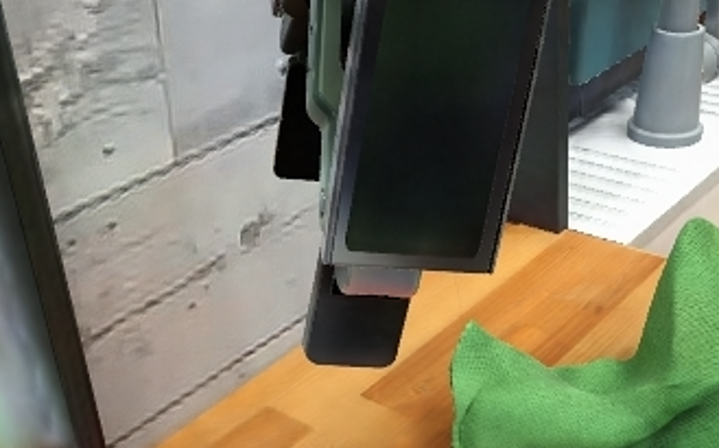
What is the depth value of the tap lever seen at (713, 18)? Roughly 73.6 cm
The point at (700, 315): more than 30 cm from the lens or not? Yes
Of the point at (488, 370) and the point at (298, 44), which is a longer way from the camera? The point at (488, 370)
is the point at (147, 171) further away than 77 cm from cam No
